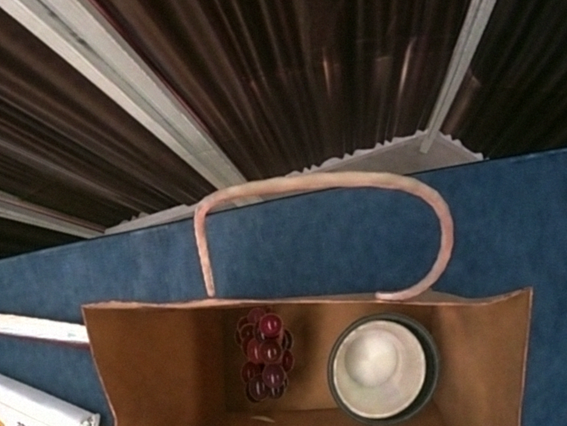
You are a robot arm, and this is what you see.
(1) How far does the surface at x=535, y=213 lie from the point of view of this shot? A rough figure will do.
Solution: 43 centimeters
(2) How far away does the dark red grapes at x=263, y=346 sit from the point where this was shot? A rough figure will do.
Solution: 33 centimeters
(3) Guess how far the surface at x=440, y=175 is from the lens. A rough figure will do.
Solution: 45 centimeters
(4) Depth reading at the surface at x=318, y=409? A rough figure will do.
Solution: 41 centimeters
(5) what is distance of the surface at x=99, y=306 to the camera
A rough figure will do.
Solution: 20 centimeters
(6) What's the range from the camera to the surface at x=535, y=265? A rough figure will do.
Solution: 42 centimeters
